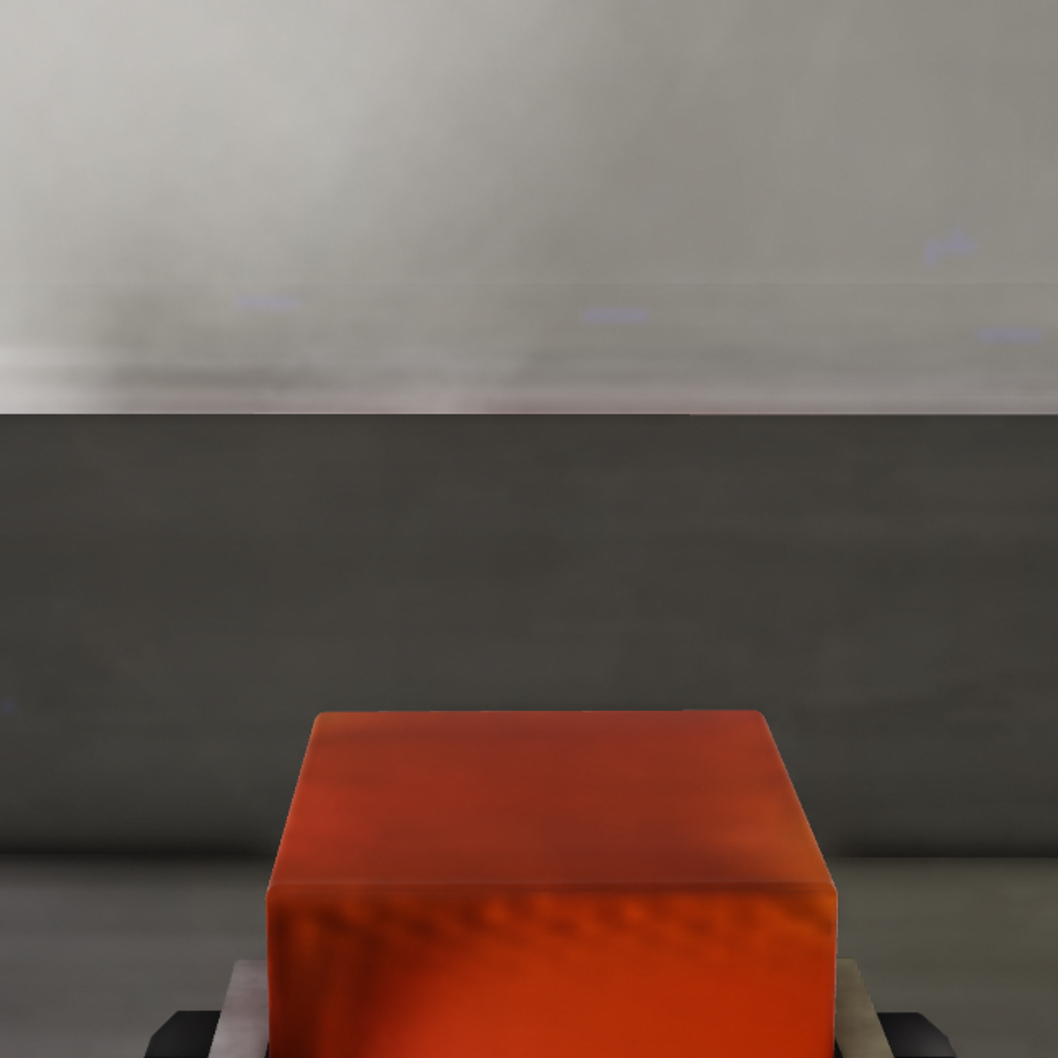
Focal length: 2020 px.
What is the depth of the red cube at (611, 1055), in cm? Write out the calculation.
True size ~ 4.9 cm
Opposite edges: (268, 1055), (832, 1055)
Size in the image = 832 - 268 = 564 px
Distance = focal length * true size / size in the image = 2020 * 4.9 / 564 = 17.5 cm
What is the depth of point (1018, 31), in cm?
15.8
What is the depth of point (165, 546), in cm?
36.7
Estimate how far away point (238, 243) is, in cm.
16.2
